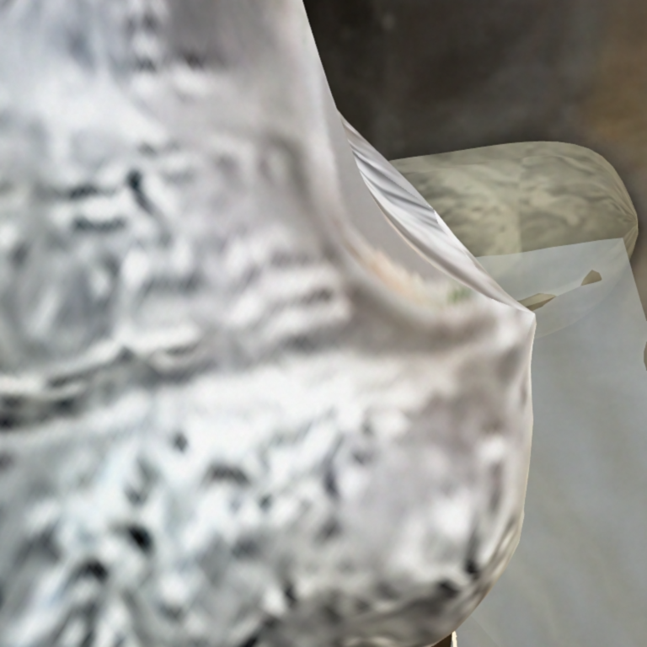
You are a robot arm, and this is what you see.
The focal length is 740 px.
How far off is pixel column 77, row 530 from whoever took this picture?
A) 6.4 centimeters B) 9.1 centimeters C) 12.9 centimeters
B

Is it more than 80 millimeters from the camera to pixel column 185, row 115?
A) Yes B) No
A

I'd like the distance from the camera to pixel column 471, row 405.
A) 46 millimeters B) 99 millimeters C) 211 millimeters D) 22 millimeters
B

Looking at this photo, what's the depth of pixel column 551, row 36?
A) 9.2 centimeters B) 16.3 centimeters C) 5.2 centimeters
B

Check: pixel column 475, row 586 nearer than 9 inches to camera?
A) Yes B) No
A

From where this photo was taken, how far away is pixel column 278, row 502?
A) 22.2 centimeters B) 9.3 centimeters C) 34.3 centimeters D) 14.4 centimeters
B

